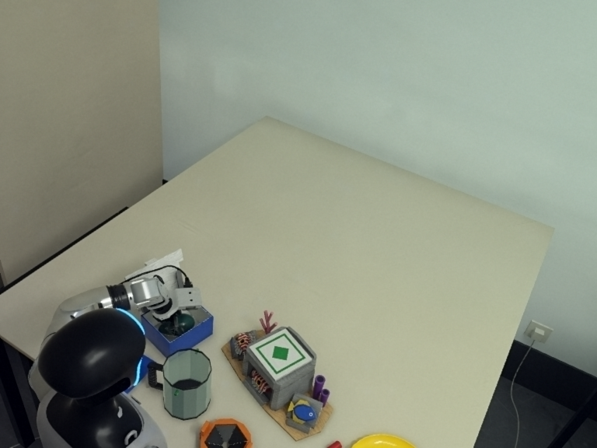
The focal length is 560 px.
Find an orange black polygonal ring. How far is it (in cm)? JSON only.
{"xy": [209, 433], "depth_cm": 120.2}
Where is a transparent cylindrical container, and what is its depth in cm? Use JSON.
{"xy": [193, 396], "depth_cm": 119.4}
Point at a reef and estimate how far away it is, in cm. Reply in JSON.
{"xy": [288, 389], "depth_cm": 125.9}
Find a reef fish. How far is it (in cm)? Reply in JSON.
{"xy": [303, 415], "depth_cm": 125.2}
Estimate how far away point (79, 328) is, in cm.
76.6
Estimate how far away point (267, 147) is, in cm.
214.1
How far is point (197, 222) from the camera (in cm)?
176.0
